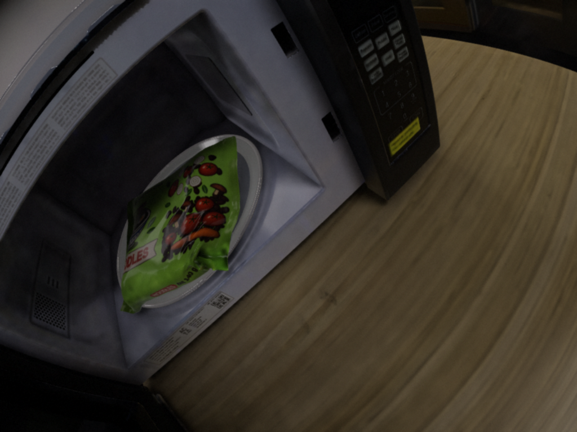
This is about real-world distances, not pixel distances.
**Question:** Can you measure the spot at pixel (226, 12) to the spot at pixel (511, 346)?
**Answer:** 29.0 centimetres

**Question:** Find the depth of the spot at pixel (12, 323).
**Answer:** 15.0 centimetres

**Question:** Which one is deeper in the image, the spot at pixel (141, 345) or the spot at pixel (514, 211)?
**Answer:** the spot at pixel (141, 345)

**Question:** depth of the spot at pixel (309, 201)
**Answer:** 24.9 centimetres

